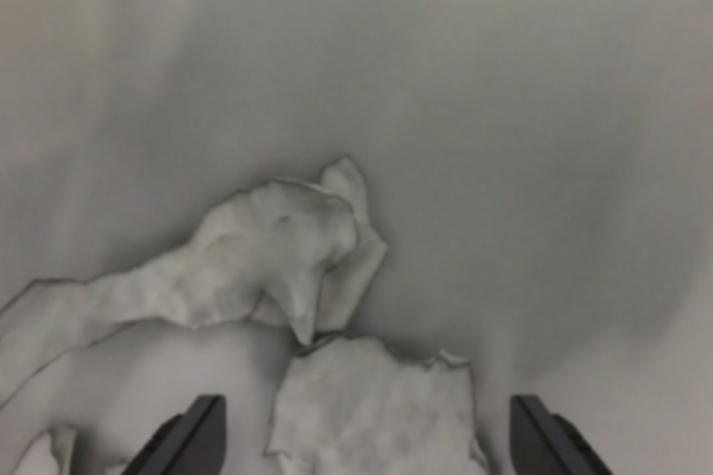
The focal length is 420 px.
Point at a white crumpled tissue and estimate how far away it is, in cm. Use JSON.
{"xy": [350, 396], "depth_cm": 14.0}
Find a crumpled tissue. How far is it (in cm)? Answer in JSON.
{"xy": [315, 272], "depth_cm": 13.6}
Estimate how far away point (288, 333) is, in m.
0.151
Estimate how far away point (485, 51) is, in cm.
14.9
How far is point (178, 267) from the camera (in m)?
0.136
